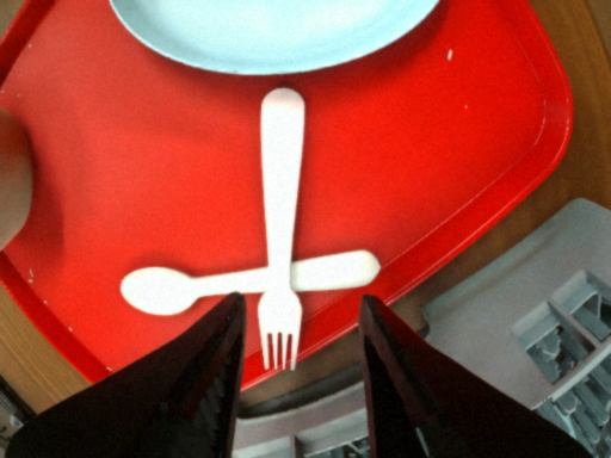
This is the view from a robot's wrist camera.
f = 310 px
To reach the white spoon at pixel (140, 289), the hand has to go left.
The horizontal offset in the image from the tool tip to the white fork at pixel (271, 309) is 2.0 cm to the left.
To center pixel (49, 371) on the tool axis, the gripper moves 26.8 cm to the left and 16.5 cm down.
Measured in the wrist cam image, pixel (407, 309)'s vertical distance from the end effector's aim line is 6.9 cm down.
In this image, pixel (598, 146) sits on the gripper's right.
For alignment with pixel (407, 309), the direction of travel is right.
